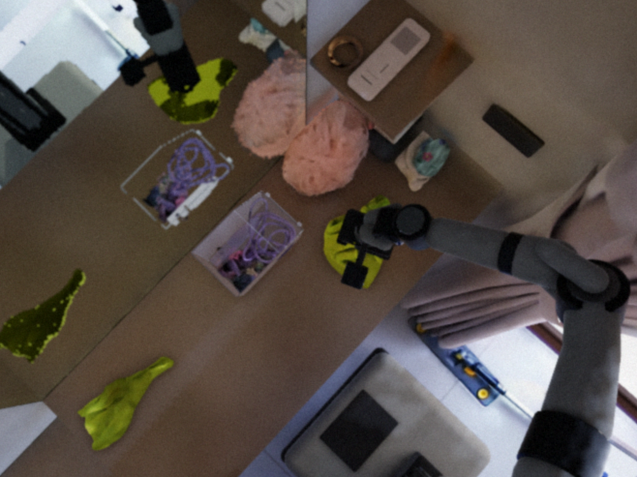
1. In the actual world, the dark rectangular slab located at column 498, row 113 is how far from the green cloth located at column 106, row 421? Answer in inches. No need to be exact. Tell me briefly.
approx 38 in
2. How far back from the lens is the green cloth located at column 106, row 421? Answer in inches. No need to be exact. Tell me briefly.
45 in or so.
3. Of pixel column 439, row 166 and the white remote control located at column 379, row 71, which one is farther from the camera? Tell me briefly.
Looks like pixel column 439, row 166.
